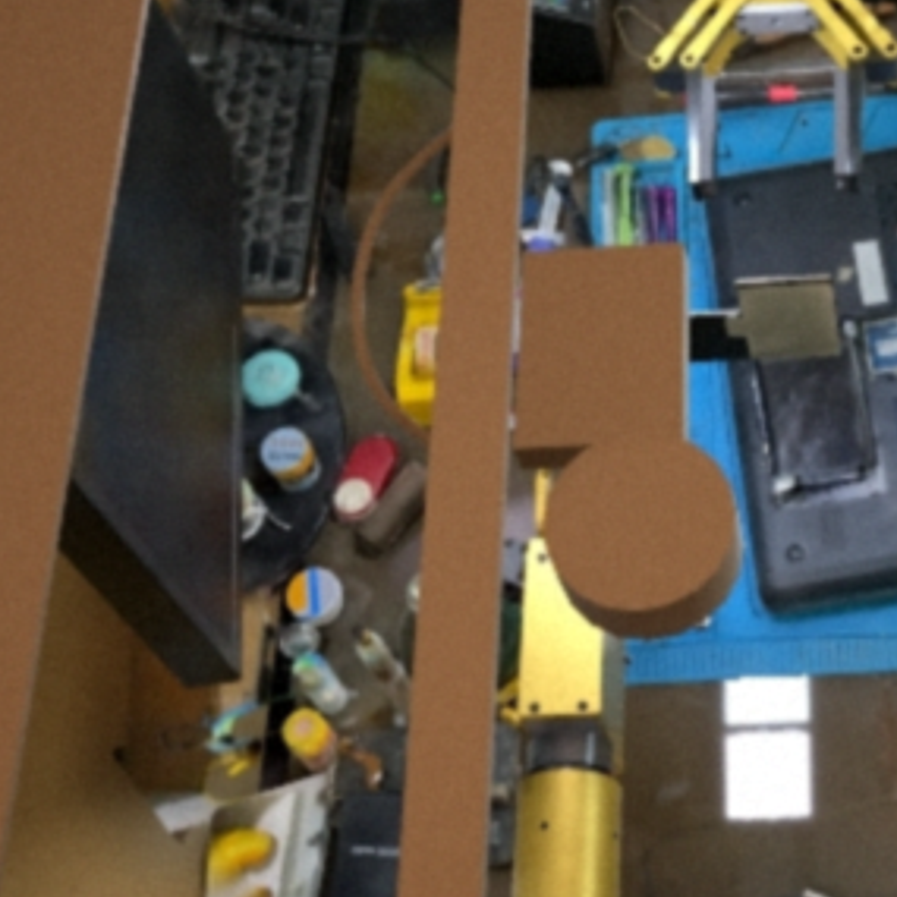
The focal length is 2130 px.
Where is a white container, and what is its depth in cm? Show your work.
Position in the image: (243, 851)
Opposite edges: (208, 859), (323, 867)
Size in the image = √((323 - 208)² + (867 - 859)²) = 115 px
True size ≈ 7.6 cm
Depth = focal length · true size / size in the image = 2130 · 7.6 / 115 = 140.8 cm
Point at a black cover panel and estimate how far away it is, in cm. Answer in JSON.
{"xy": [728, 338], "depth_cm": 116.8}
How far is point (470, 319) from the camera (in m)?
0.658
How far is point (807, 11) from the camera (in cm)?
120.1
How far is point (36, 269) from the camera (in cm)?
65.1
